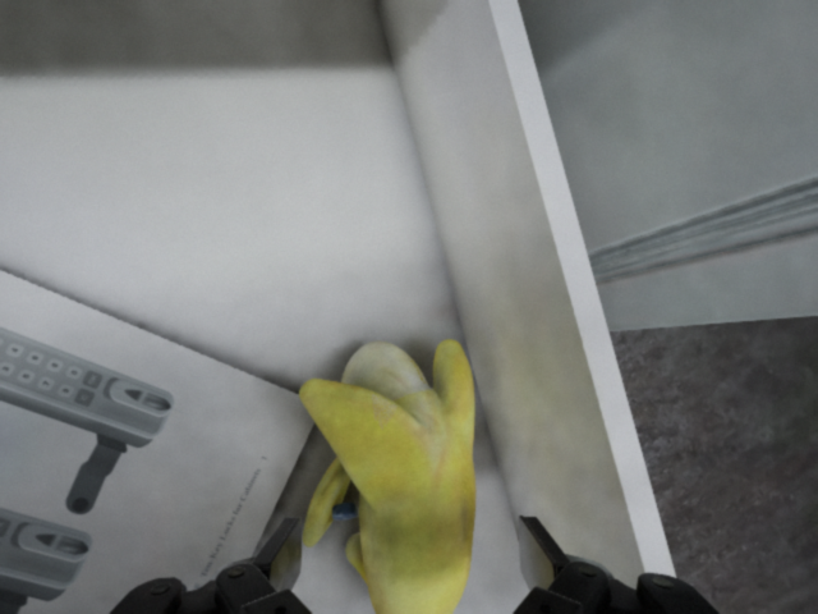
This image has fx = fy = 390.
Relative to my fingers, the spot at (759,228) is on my right.
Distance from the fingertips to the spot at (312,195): 17.0 centimeters.
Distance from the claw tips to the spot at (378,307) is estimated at 10.8 centimeters.
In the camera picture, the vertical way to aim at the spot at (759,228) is up.
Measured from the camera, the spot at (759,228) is 19.1 centimeters away.
